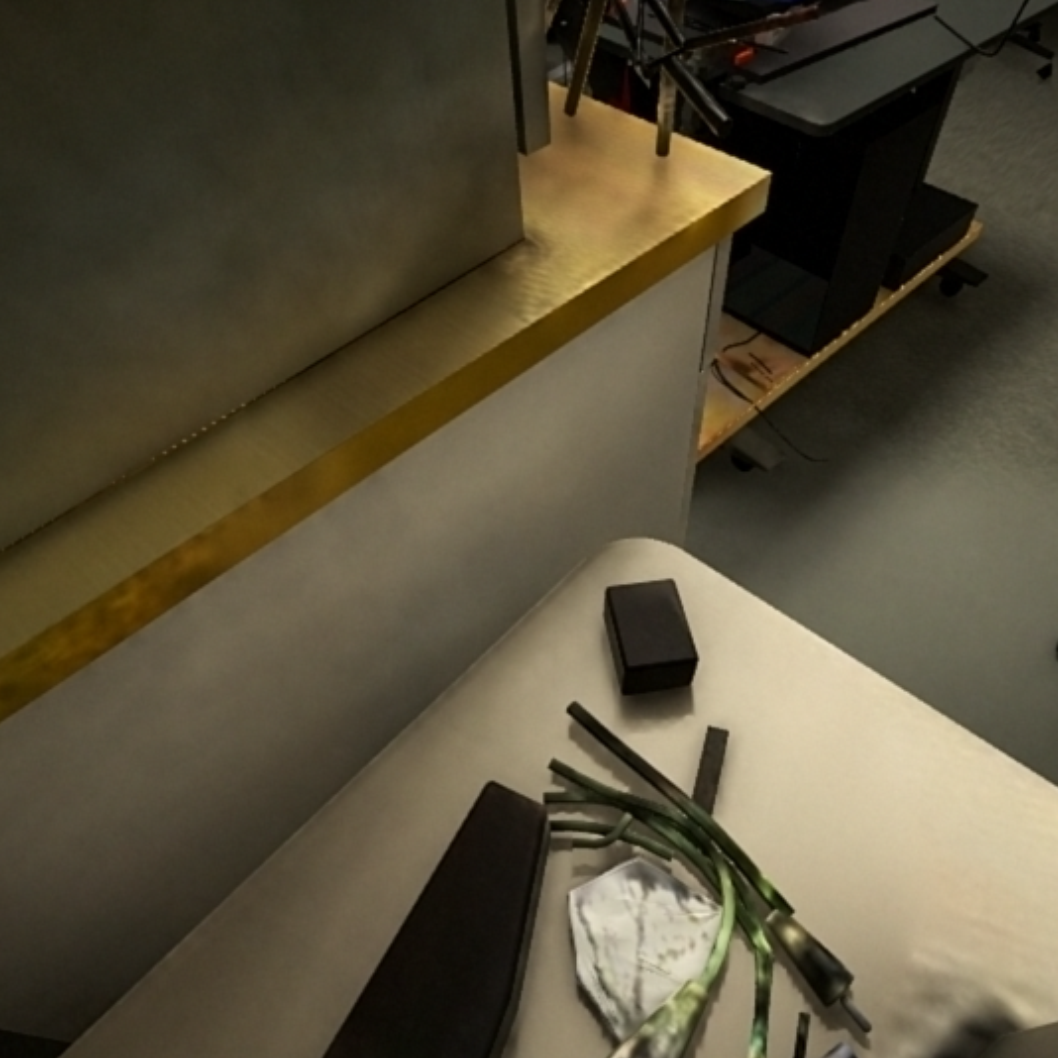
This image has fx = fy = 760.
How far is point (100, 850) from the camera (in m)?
0.38
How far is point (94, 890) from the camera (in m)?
0.39
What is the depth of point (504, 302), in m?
0.42
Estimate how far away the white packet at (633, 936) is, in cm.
35.7
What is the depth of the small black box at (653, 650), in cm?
46.3
